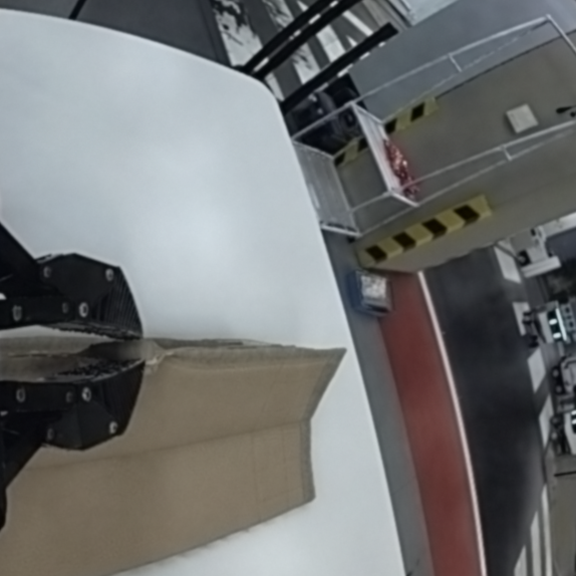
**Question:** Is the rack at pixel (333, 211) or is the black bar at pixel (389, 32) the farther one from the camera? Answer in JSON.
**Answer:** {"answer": "rack"}

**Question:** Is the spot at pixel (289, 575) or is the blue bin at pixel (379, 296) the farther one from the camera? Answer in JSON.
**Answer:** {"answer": "blue bin at pixel (379, 296)"}

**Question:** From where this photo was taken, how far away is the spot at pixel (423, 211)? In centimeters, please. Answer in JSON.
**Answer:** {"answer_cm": 197.4}

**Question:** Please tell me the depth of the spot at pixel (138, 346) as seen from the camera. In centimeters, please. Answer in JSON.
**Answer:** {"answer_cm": 19.1}

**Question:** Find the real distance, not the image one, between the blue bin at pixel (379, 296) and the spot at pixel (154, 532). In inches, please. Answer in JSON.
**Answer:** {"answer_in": 75.0}

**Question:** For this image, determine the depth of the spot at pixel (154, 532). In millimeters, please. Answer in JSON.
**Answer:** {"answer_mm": 219}

